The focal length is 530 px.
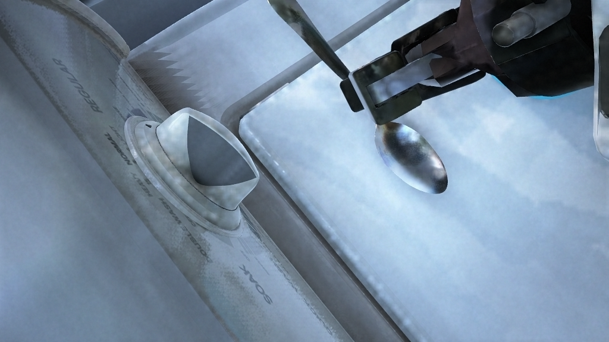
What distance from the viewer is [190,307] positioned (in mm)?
174

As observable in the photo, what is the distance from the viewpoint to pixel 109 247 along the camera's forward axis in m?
0.168

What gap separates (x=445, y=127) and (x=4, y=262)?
30.8 cm

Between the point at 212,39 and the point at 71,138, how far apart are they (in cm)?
21.7

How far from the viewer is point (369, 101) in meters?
0.235

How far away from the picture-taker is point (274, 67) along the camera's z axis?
392mm

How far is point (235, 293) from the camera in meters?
0.201

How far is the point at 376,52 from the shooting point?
15.88 inches

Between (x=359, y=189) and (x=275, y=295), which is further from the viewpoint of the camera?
(x=359, y=189)

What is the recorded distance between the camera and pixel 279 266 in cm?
26.6

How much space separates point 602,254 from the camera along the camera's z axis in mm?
373

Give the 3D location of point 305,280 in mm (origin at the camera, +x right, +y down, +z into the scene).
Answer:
(1, 70, 339)

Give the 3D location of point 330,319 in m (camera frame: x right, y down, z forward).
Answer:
(0.014, 0.079, 0.283)

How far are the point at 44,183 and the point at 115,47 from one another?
0.195 meters

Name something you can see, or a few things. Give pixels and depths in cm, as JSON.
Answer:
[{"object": "spoon", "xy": [413, 151], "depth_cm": 33.7}]

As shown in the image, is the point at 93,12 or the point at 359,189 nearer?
the point at 93,12
